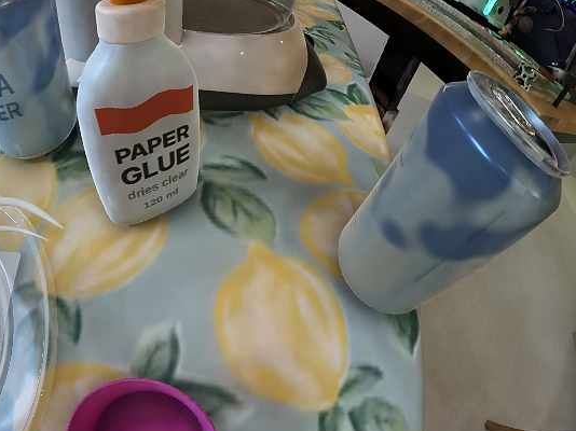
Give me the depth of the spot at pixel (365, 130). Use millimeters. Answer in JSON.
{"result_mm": 267}
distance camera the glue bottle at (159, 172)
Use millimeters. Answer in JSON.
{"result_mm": 136}
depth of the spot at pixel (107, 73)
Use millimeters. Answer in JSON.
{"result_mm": 86}
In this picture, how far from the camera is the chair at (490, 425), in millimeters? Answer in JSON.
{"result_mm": 837}
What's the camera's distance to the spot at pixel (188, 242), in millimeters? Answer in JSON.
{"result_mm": 161}
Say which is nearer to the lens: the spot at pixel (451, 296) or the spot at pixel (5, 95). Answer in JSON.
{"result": "spot at pixel (5, 95)"}
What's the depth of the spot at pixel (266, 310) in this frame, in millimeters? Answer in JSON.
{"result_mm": 152}
